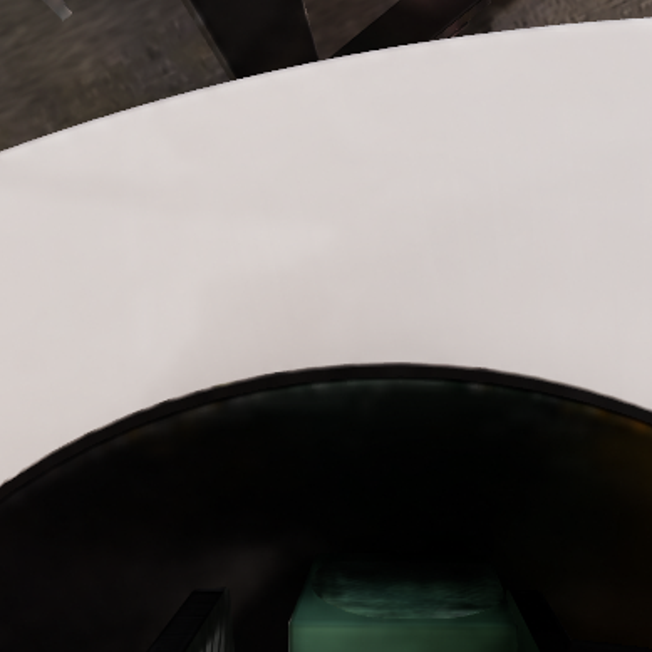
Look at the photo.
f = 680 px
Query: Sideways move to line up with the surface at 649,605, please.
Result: The left/right displacement of the surface at 649,605 relative to the tool tip is 55 millimetres to the right.
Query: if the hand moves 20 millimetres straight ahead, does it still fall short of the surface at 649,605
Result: no
